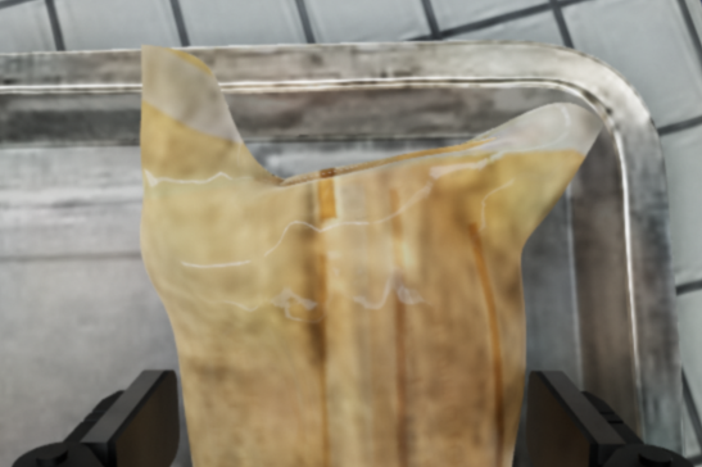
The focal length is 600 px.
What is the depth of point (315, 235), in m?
0.111
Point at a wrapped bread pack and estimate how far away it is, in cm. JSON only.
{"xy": [403, 320], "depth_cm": 11.5}
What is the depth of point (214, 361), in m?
0.122
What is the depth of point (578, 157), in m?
0.123
